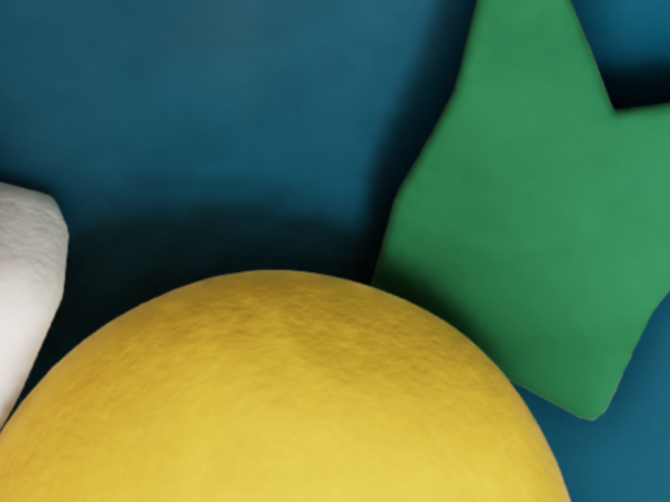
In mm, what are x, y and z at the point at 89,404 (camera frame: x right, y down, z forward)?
(-28, 17, 207)

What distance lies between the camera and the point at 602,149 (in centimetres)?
21.4

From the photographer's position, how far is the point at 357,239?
0.242 metres

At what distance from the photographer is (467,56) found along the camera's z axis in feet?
0.701

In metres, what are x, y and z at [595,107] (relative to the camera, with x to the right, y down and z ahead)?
(0.030, -0.016, 0.214)

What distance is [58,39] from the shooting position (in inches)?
8.86

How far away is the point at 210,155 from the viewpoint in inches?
9.23

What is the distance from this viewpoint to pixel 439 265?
229 mm

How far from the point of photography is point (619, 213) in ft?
0.712

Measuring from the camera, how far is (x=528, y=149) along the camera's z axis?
0.708 ft

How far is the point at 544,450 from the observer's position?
0.707ft
